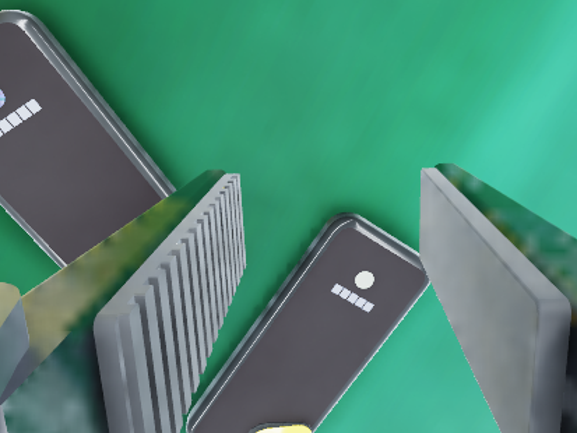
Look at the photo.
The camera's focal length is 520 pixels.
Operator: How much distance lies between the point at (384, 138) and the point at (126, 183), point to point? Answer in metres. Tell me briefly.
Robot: 0.090 m or so.
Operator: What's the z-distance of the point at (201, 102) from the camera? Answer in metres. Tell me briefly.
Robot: About 0.178 m.
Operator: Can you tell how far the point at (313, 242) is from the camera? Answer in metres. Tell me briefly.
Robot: 0.194 m.
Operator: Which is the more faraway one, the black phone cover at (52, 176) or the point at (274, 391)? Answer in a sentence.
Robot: The more distant is the point at (274, 391).
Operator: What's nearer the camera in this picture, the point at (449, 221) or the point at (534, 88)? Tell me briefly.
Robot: Closer: the point at (449, 221)
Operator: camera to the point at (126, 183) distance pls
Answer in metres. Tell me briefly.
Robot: Maybe 0.177 m.
